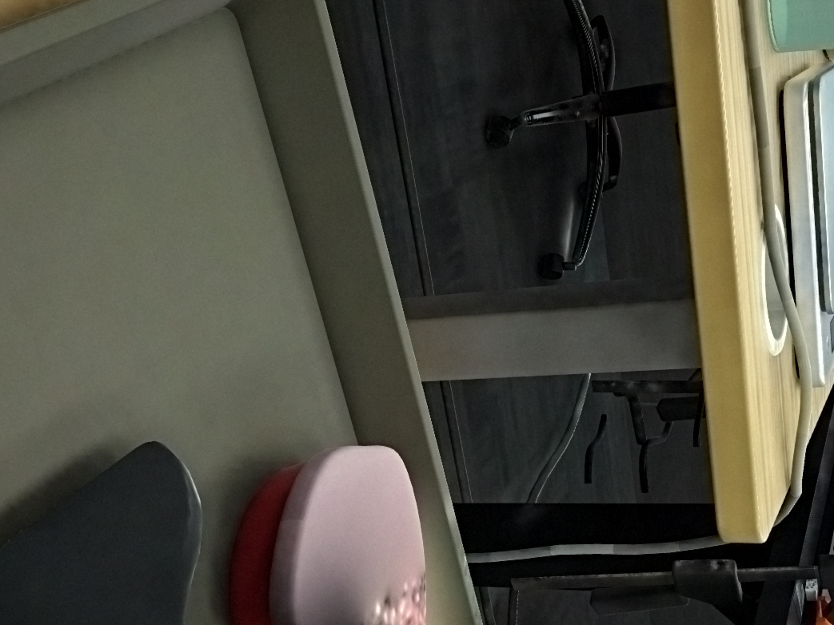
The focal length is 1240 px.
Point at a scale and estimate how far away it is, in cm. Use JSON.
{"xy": [808, 187], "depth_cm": 78.0}
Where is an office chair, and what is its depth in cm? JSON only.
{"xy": [501, 128], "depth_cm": 238.9}
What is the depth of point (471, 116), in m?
2.36
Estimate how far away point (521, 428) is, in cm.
259.1
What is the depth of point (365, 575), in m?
0.40
